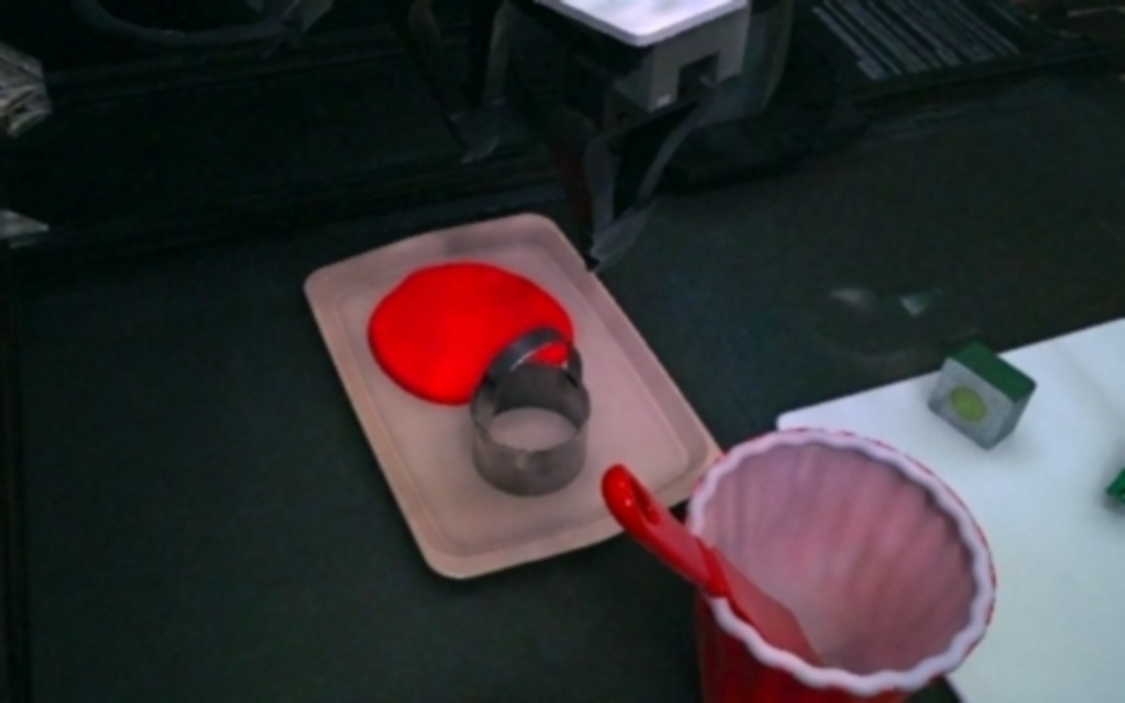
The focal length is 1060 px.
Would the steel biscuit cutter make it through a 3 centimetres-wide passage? no
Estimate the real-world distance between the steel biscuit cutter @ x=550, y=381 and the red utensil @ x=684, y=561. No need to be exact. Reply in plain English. The steel biscuit cutter @ x=550, y=381 and the red utensil @ x=684, y=561 are 21 centimetres apart.
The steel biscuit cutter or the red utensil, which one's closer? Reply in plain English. Of the two, the red utensil and the steel biscuit cutter, the one nearest the camera is the red utensil.
